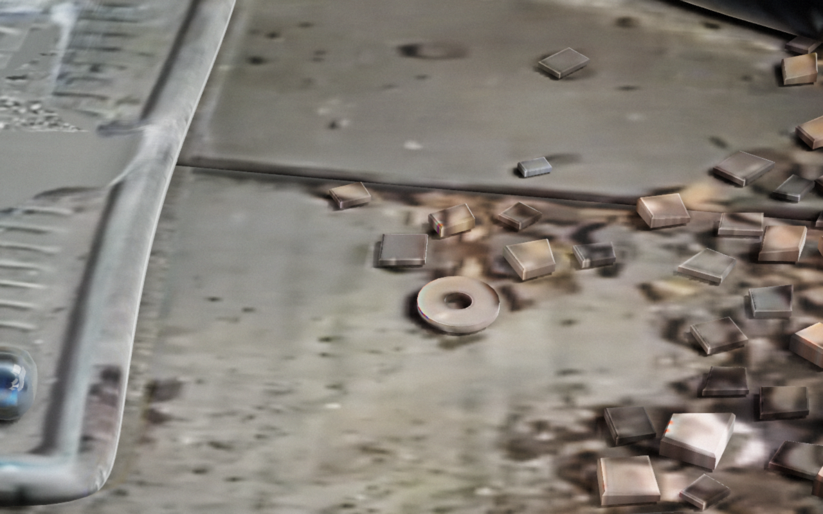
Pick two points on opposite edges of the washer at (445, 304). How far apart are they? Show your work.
Actual size ≈ 1.8 cm
Edges: (417, 304), (499, 304)
Size in the image = 499 - 417 = 82 px
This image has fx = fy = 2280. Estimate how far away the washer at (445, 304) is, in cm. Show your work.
Depth = focal length · actual size / size in the image = 2280 · 1.8 / 82 = 50.0 cm
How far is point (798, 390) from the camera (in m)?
0.475
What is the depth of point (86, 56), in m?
0.572
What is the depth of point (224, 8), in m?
0.592
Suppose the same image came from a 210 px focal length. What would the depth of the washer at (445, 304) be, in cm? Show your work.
Depth = focal length · actual size / size in the image = 210 · 1.8 / 82 = 4.6 cm
